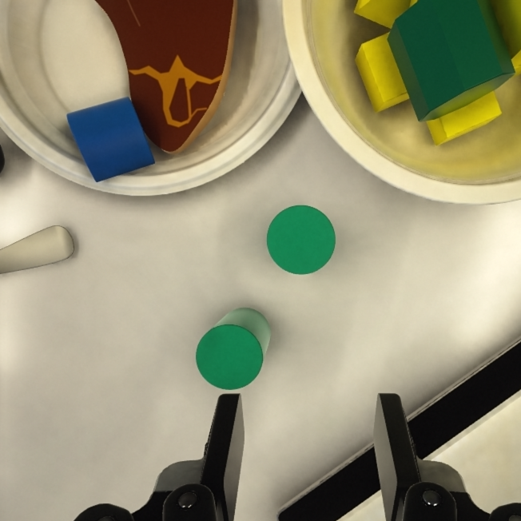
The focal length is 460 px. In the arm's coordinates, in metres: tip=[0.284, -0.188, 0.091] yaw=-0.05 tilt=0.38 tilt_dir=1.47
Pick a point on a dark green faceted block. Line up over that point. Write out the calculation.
Dark green faceted block: at (463, 53)
Spot straight below the gripper: (305, 349)
Error right in the picture: about 0.060 m
Error up in the picture: about 0.129 m
Picture right, in the arm's axes = (cos(yaw), sin(yaw)) = (cos(-0.05), sin(-0.05)) = (0.999, -0.050)
Picture up, in the arm's axes = (-sin(yaw), cos(yaw)) = (0.050, 0.999)
Move = error right * picture right + error up * picture up = 0.060 * (0.999, -0.050) + 0.129 * (0.050, 0.999) = (0.066, 0.126) m
New position = tip + move = (0.284, -0.188) + (0.066, 0.126) = (0.350, -0.062) m
Length of the move = sqrt(0.066^2 + 0.126^2) = 0.142 m
Lined up to begin with (within 0.02 m)? 0.142 >= 0.02, so no
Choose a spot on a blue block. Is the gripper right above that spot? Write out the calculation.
Blue block: at (115, 147)
Spot straight below the gripper: (305, 349)
Error right in the picture: about -0.088 m
Error up in the picture: about 0.102 m
Picture right, in the arm's axes = (cos(yaw), sin(yaw)) = (cos(-0.05), sin(-0.05)) = (0.999, -0.050)
Picture up, in the arm's axes = (-sin(yaw), cos(yaw)) = (0.050, 0.999)
Move = error right * picture right + error up * picture up = -0.088 * (0.999, -0.050) + 0.102 * (0.050, 0.999) = (-0.083, 0.106) m
New position = tip + move = (0.284, -0.188) + (-0.083, 0.106) = (0.201, -0.082) m
Length of the move = sqrt((-0.083)^2 + 0.106^2) = 0.135 m
Lined up (within 0.02 m)? 0.135 >= 0.02, so no
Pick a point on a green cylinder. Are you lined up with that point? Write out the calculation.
Green cylinder: at (300, 240)
Spot straight below the gripper: (305, 349)
Error right in the picture: about -0.003 m
Error up in the picture: about 0.059 m
Picture right, in the arm's axes = (cos(yaw), sin(yaw)) = (cos(-0.05), sin(-0.05)) = (0.999, -0.050)
Picture up, in the arm's axes = (-sin(yaw), cos(yaw)) = (0.050, 0.999)
Move = error right * picture right + error up * picture up = -0.003 * (0.999, -0.050) + 0.059 * (0.050, 0.999) = (0.000, 0.059) m
New position = tip + move = (0.284, -0.188) + (0.000, 0.059) = (0.284, -0.129) m
Length of the move = sqrt(0.000^2 + 0.059^2) = 0.059 m
Lined up (within 0.02 m)? 0.059 >= 0.02, so no
